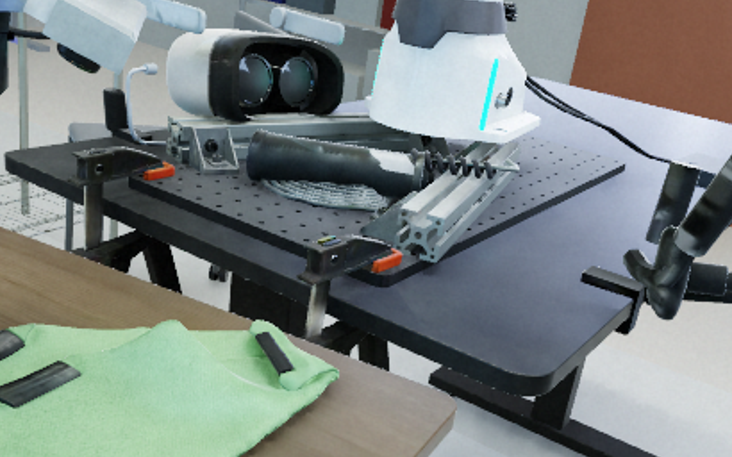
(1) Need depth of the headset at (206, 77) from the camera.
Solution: 877 millimetres
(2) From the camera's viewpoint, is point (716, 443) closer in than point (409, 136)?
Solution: no
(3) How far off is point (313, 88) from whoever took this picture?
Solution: 978 millimetres
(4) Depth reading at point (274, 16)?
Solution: 1055 millimetres
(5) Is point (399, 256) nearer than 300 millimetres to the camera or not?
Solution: no
